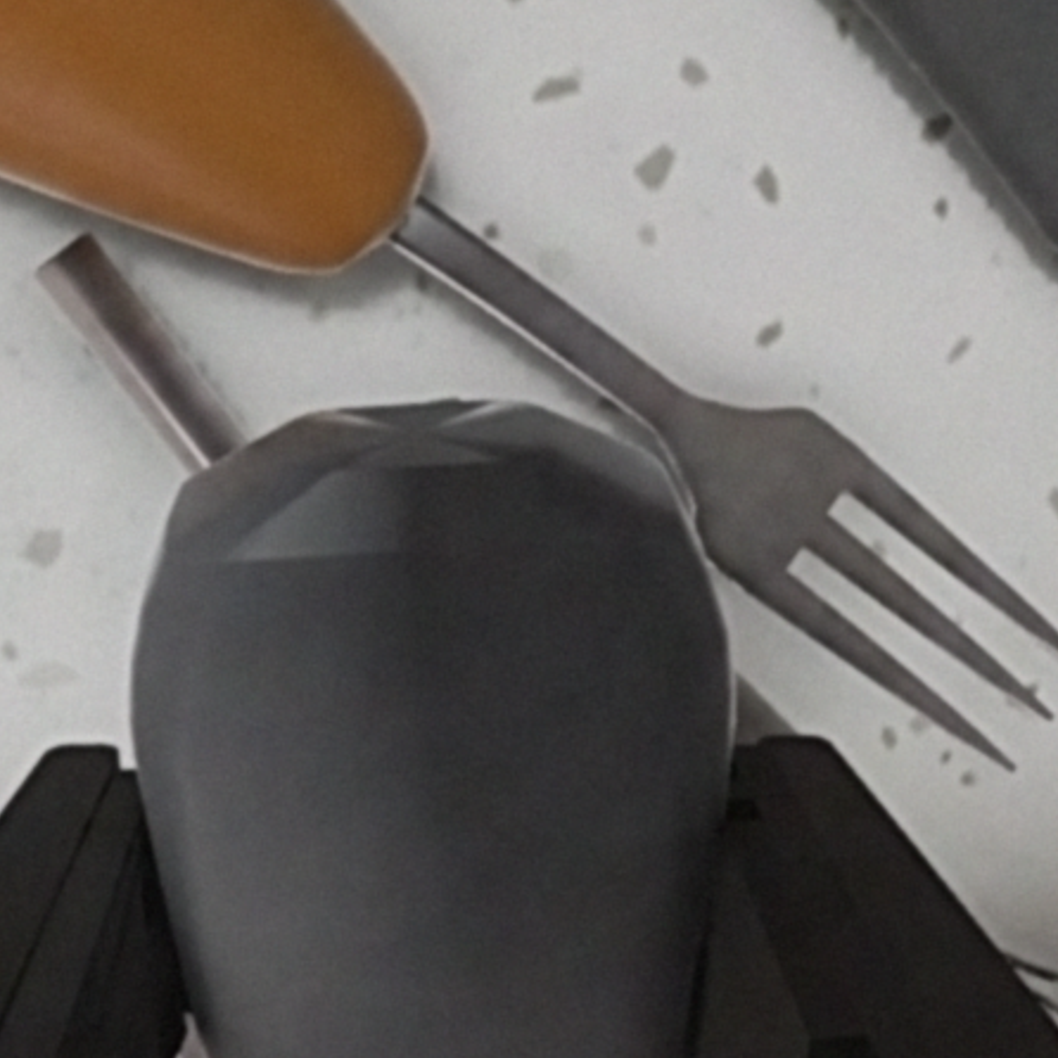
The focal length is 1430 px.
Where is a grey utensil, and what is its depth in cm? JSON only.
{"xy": [406, 957], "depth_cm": 6.2}
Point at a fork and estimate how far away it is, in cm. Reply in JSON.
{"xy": [167, 65], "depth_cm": 9.0}
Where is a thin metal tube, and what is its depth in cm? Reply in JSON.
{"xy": [174, 394], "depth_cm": 11.1}
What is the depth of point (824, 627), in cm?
13.5
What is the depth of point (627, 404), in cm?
11.6
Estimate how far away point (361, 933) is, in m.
0.06
